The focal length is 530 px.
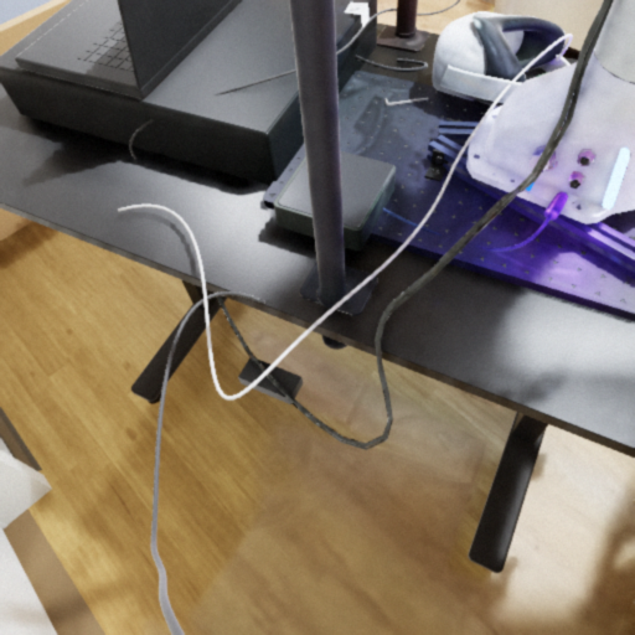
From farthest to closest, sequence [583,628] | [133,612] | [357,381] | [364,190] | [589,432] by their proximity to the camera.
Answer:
1. [357,381]
2. [133,612]
3. [583,628]
4. [364,190]
5. [589,432]

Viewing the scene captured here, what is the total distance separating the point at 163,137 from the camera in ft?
2.43

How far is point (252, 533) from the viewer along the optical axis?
1.18 m

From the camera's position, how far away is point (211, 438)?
131.5 cm

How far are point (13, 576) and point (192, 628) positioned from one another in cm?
39.2

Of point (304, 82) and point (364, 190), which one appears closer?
point (304, 82)

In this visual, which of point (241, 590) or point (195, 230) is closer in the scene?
point (195, 230)

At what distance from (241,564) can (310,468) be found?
0.26 m

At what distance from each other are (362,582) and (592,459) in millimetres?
591

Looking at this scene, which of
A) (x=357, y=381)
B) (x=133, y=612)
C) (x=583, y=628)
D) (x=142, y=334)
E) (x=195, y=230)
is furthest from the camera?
(x=142, y=334)

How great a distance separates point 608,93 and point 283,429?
101.3 centimetres

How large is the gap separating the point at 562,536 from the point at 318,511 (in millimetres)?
527

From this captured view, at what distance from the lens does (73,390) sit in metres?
1.42

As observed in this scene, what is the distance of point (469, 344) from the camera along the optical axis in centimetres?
56.6

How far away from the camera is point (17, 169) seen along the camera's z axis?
786 millimetres

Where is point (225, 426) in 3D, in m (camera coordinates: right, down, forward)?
(-0.233, 0.273, 1.330)

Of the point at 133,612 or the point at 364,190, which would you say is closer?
the point at 364,190

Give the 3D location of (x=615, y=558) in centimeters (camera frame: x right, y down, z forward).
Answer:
(61.9, 50.1, 109.8)

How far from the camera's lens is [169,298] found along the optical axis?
1568 millimetres

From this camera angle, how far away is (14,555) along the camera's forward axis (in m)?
1.18

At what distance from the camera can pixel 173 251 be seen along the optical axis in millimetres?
673

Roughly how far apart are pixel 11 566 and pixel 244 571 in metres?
0.50

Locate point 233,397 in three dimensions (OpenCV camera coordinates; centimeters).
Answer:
(-8.2, 7.8, 51.8)
